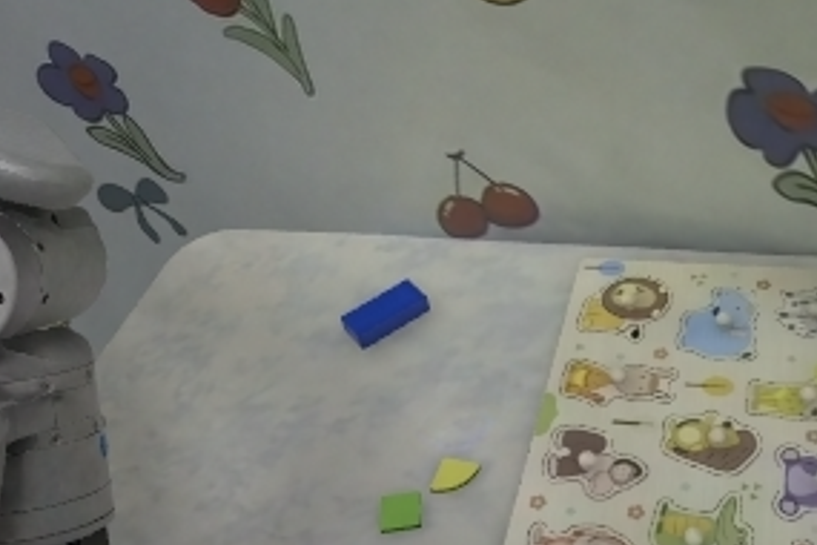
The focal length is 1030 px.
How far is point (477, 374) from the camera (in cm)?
73.6
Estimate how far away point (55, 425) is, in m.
0.446
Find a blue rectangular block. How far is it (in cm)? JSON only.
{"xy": [359, 328], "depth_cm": 76.9}
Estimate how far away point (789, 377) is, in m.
0.684
